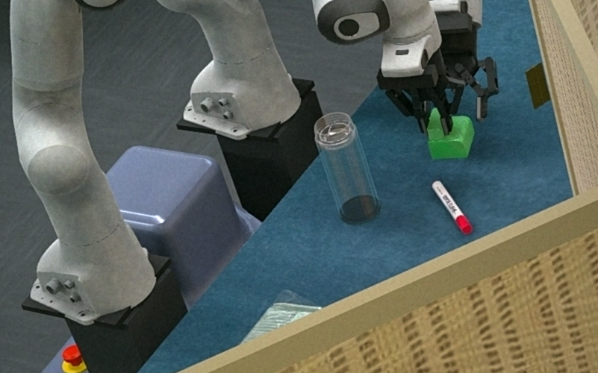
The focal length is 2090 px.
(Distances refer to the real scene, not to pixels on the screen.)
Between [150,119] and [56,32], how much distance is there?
209.7 centimetres

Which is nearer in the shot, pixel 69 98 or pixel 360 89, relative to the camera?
pixel 69 98

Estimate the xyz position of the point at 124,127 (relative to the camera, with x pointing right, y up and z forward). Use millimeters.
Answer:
(-439, 147, 5257)

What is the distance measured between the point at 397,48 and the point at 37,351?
1687 millimetres

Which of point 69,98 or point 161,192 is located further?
point 161,192

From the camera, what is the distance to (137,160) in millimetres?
3771

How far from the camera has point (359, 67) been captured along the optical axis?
5.192 metres

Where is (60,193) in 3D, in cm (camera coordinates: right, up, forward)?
(-37.1, -1.1, 325.2)

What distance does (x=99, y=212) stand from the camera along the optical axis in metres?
3.365

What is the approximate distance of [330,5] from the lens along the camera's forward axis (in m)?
3.198

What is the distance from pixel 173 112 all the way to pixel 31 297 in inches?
69.24

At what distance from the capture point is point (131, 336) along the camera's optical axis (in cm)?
345.6

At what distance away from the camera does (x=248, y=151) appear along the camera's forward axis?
3808 mm

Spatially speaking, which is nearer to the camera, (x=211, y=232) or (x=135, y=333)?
(x=135, y=333)

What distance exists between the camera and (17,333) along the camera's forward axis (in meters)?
4.717

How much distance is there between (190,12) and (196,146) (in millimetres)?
1528

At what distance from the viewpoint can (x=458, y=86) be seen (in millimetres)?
3314
